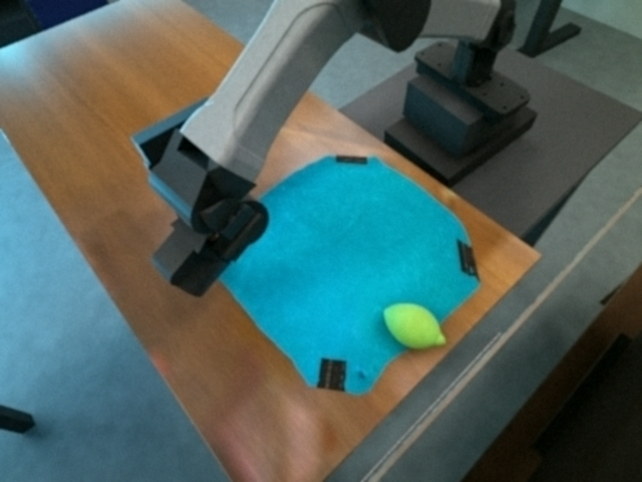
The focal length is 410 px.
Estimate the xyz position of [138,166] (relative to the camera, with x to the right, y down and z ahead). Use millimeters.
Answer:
(-298, -122, 674)

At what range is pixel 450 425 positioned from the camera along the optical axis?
3.714ft

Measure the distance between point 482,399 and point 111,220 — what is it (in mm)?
1059

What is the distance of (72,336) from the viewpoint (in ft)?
4.31

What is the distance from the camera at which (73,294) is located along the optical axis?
4.578 ft

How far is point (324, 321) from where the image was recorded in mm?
514

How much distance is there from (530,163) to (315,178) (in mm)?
416

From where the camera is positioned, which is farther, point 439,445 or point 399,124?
point 439,445

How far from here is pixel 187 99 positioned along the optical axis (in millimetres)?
761

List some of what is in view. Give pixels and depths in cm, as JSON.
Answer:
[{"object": "green lemon", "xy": [420, 332], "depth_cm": 45.5}]

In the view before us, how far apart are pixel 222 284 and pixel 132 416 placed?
867mm

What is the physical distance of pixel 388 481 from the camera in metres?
1.06

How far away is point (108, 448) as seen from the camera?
1.13m

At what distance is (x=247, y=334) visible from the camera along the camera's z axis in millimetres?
510

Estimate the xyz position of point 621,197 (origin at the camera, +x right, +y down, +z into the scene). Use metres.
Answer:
(1.117, -0.162, 1.531)

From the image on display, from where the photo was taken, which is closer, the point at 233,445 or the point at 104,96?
the point at 233,445

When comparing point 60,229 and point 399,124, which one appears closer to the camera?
point 399,124

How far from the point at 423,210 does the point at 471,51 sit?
0.824ft
